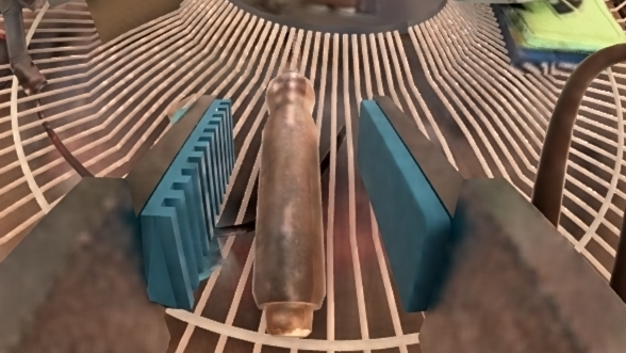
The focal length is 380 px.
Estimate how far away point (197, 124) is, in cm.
6.9
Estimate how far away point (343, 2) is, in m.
0.11
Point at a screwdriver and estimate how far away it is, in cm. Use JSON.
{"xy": [294, 178], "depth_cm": 8.2}
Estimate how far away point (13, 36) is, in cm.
11.2
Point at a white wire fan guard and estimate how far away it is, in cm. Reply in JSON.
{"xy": [332, 7], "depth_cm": 11.2}
